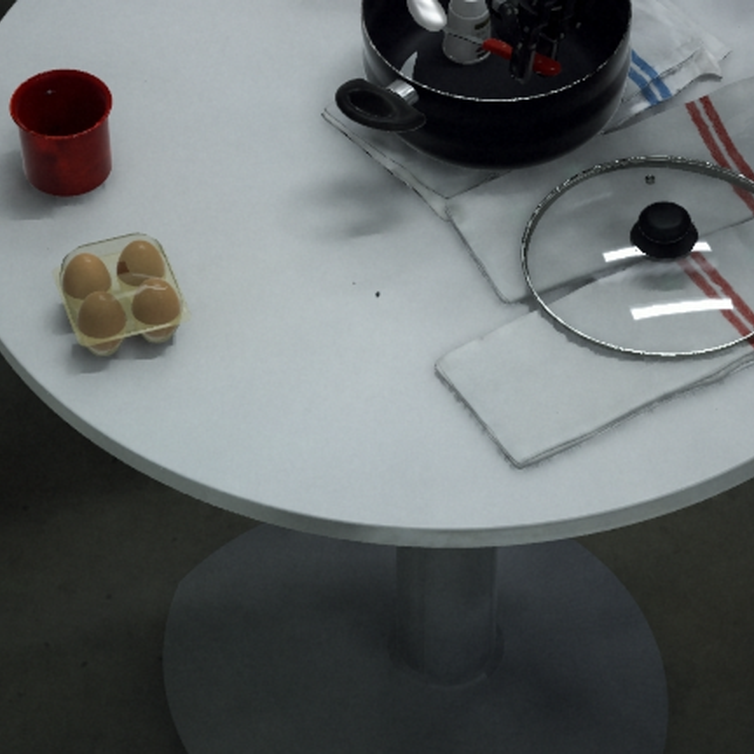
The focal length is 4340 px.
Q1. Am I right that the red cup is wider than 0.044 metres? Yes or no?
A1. Yes.

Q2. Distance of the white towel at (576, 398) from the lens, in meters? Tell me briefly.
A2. Maybe 3.67 metres.

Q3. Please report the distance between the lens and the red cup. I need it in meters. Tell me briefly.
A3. Close to 3.82 metres.

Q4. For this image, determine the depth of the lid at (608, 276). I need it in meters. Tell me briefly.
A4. Looks like 3.73 metres.

